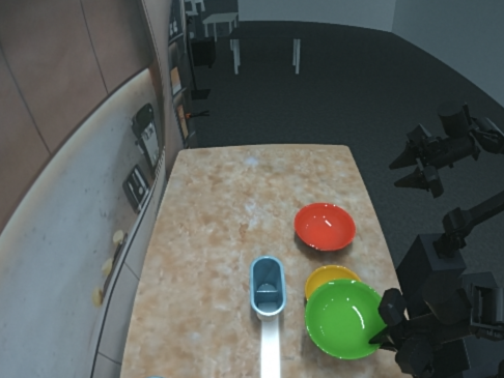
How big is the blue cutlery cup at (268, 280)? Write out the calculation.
Real size: about 15.1 cm
Edges: (268, 255), (268, 321)
Size in the image = 321 - 255 = 66 px
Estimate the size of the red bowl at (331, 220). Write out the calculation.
Real size: about 17.2 cm
Edges: (294, 226), (355, 226)
Size in the image = 355 - 294 = 61 px
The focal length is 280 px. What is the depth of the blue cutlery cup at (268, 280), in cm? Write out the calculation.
Distance from the camera = focal length * real size / size in the image = 280 * 15.1 / 66 = 64.1 cm
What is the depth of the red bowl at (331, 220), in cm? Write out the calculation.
Distance from the camera = focal length * real size / size in the image = 280 * 17.2 / 61 = 79.0 cm
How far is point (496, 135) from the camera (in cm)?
41.8
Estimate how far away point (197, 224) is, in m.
0.84
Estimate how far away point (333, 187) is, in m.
0.94
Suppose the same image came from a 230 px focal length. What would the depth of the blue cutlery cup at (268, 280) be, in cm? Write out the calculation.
Distance from the camera = focal length * real size / size in the image = 230 * 15.1 / 66 = 52.6 cm
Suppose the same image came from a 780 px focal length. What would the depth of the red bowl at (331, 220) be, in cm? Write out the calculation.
Distance from the camera = focal length * real size / size in the image = 780 * 17.2 / 61 = 219.9 cm
